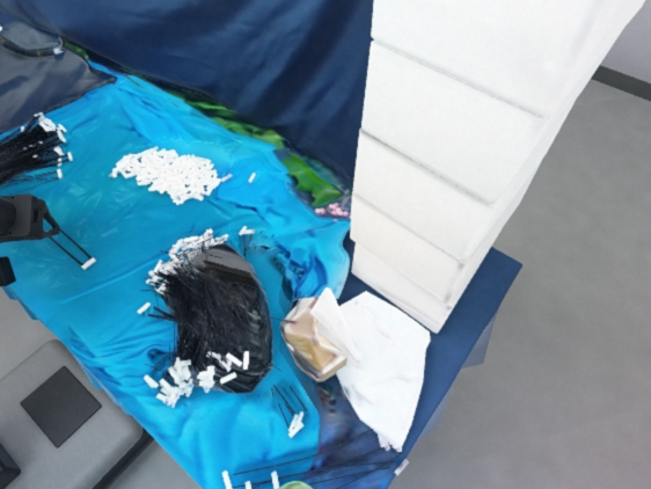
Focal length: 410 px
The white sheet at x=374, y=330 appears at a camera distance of 0.79 metres.
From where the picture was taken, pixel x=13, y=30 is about 1.43 metres away.
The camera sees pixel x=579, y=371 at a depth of 1.54 metres.
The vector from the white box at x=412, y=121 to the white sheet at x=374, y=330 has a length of 0.42 metres.
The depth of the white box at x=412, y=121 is 0.52 metres.
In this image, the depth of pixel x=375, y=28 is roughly 0.48 metres.
